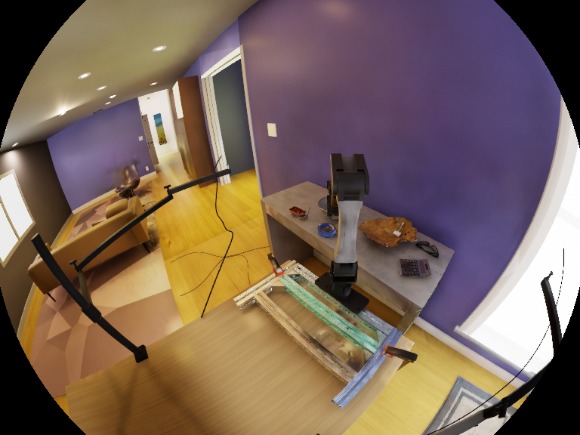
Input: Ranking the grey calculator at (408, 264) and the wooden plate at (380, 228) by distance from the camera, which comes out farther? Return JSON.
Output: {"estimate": "wooden plate"}
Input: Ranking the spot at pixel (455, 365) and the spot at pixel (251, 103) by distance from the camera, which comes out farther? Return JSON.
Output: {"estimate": "spot at pixel (251, 103)"}
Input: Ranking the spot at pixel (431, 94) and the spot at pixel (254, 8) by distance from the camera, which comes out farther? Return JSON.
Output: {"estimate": "spot at pixel (254, 8)"}
